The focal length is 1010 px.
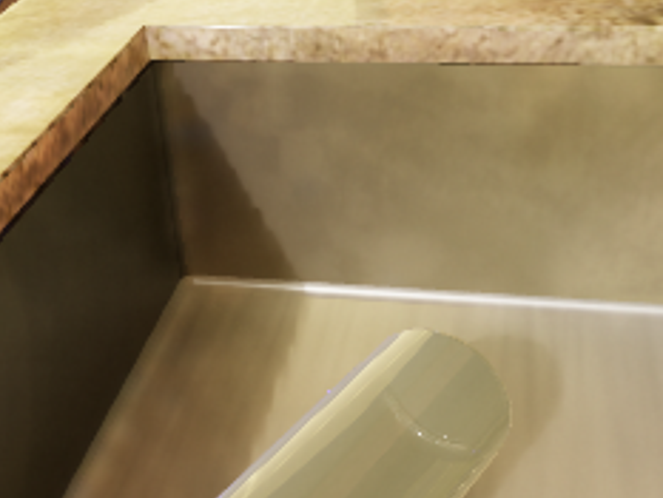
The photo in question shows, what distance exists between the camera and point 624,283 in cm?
54.4

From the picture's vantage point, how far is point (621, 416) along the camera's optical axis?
479mm

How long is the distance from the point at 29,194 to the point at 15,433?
0.308 ft

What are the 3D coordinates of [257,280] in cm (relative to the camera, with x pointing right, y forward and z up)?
(-4.3, 58.2, -1.8)

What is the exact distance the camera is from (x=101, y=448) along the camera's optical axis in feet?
1.52

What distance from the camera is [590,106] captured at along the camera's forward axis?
0.50 meters

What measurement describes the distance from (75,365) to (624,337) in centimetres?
28.1

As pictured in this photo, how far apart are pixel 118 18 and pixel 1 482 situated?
0.26 metres

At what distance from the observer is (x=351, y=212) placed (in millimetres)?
550

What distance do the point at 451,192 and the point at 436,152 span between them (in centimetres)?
2.3

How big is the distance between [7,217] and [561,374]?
281mm

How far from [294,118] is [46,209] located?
16.5 centimetres

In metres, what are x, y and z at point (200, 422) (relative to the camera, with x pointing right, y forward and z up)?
(-0.064, 0.481, -0.084)

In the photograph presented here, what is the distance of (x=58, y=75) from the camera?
0.46 meters

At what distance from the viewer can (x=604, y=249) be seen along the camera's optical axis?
0.54 metres

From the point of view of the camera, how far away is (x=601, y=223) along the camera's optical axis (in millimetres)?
529

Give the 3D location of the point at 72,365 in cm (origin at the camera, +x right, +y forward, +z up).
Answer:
(-11.4, 43.4, -5.1)

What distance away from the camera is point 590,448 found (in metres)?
0.46
